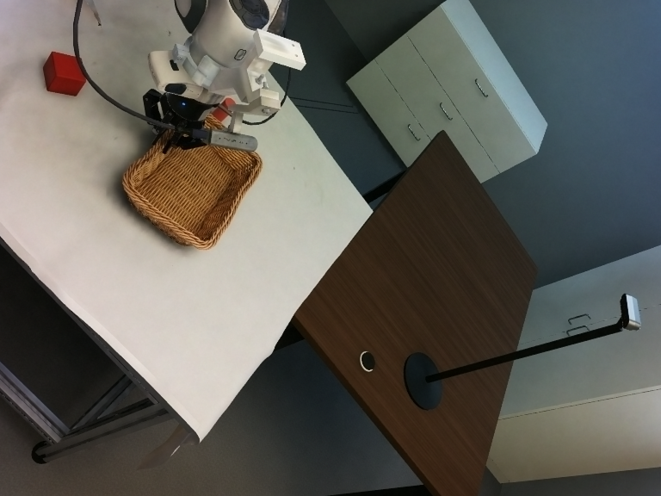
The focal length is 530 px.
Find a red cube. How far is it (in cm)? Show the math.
Location: (67, 71)
Edges: (61, 93), (68, 55)
Size in pixels = √((68 - 61)² + (93 - 55)²) = 39 px
True size ≈ 6.7 cm
Depth = focal length · true size / size in pixels = 530 · 6.7 / 39 = 91.1 cm
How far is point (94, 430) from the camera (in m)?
1.10
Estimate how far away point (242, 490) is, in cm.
171.7
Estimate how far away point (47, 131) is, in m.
0.91
